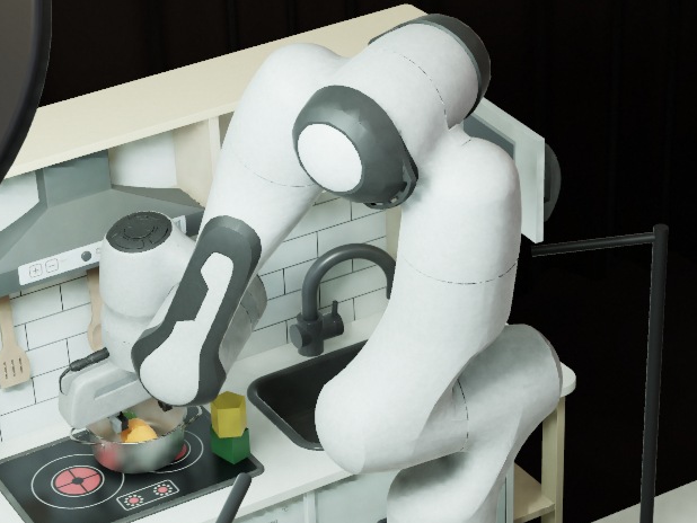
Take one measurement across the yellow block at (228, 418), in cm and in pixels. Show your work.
Actual size ≈ 5.3 cm
Edges: (226, 391), (230, 437)
Apparent size = √((230 - 226)² + (437 - 391)²) = 46 px
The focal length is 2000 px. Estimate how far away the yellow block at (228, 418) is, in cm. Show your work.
Depth = focal length × actual size / apparent size = 2000 × 5.3 / 46 = 230.4 cm
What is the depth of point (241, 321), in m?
2.067
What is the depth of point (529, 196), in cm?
212.9
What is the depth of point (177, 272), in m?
2.082
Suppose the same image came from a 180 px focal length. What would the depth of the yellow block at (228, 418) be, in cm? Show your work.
Depth = focal length × actual size / apparent size = 180 × 5.3 / 46 = 20.7 cm
